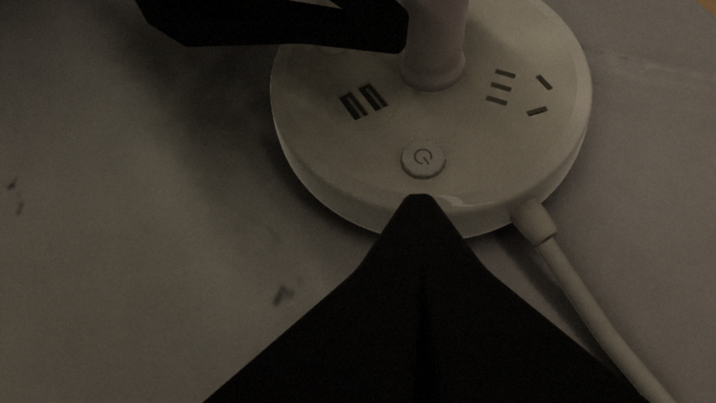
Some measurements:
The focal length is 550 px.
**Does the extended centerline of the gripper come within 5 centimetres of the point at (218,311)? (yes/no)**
No.

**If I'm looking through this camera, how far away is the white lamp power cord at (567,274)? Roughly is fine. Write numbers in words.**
Eighteen centimetres.

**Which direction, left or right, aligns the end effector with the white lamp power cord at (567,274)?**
Right.

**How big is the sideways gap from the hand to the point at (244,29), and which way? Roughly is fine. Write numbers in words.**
Five centimetres to the left.

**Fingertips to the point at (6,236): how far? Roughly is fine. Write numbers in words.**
Eighteen centimetres.

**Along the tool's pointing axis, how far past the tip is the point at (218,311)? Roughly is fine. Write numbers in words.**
Five centimetres.

